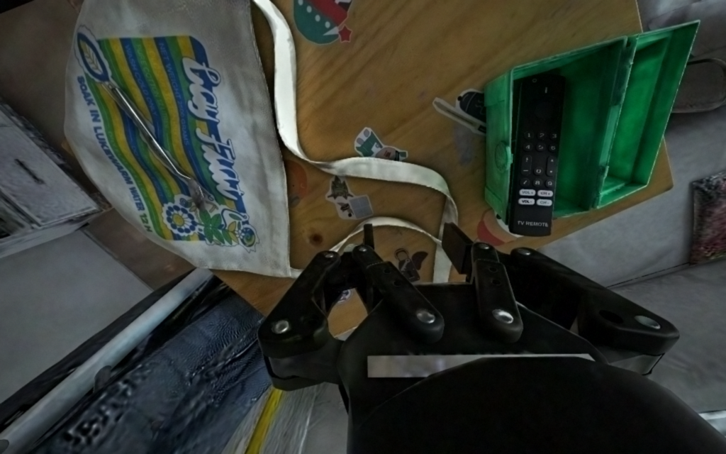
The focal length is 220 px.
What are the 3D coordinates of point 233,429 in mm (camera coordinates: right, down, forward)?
(-255, 400, 430)

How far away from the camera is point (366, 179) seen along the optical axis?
0.28m

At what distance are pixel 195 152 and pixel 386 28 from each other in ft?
0.85

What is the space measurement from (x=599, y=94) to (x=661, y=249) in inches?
44.71

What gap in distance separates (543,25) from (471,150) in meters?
0.12

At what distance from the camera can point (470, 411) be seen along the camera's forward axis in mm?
34

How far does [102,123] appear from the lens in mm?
274

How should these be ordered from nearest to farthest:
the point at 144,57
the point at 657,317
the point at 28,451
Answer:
the point at 657,317
the point at 144,57
the point at 28,451

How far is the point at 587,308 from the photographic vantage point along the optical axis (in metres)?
0.08

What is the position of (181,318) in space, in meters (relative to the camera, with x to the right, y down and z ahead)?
(-0.426, 0.213, 0.509)

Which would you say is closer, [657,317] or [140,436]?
[657,317]

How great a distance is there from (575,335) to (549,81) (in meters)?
0.24

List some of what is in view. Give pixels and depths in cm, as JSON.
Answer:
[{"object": "black remote control", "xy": [534, 173], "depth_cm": 20.7}, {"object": "bag", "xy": [204, 60], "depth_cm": 23.6}]

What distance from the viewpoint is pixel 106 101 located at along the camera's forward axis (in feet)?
0.87

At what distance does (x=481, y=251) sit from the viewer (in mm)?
116

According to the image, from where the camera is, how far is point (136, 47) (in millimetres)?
235

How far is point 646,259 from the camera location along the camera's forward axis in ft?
2.75

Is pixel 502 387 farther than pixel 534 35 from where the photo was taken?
No
